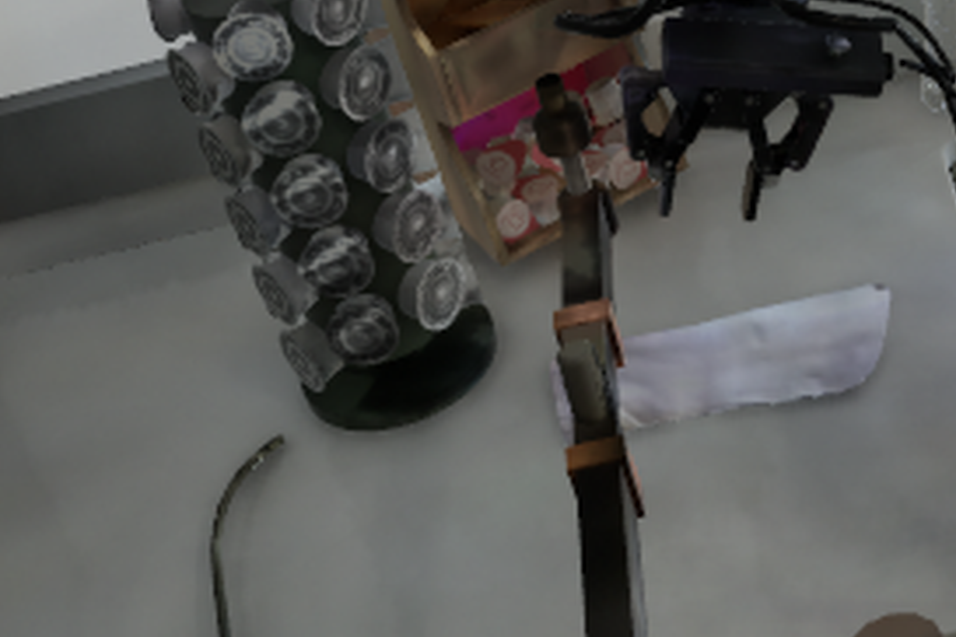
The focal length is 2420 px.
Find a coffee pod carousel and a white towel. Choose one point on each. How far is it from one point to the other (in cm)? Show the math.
Coffee pod carousel: pixel (334, 264), depth: about 163.8 cm
White towel: pixel (793, 348), depth: about 167.4 cm
Offset across the image: about 31.8 cm
Depth offset = 167.4 - 163.8 = 3.6 cm
Distance = sqrt(offset across the image^2 + depth offset^2) = sqrt(31.8^2 + 3.6^2) = 32.0 cm
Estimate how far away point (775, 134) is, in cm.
191.1
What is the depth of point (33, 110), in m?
2.025
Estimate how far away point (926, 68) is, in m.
1.484
